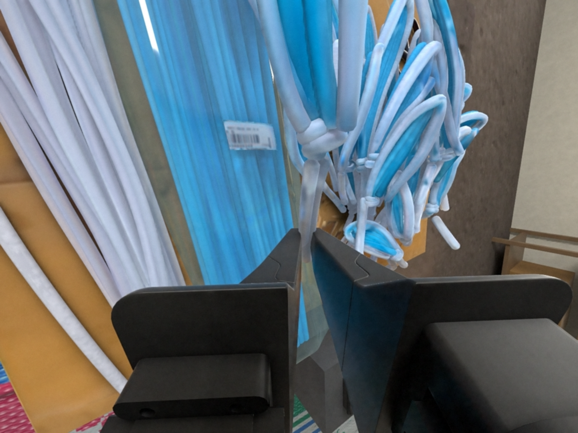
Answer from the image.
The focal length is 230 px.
**How much distance separates the camera from the long white stick at <26, 262>? Use cm. Just the number.**
11.3

**How far off is pixel <412, 156> from whoever took this picture? Use cm. Just the number.**
19.0

**Pixel <399, 70> — depth? Use cm. Just the number.**
23.5

**Compare the depth of pixel <6, 230> and pixel <463, 166>. Which is farther?**
pixel <463, 166>

**Measure pixel <463, 166> to the long white stick at <26, 262>, straight line. Use cm. Just the number.**
176.3

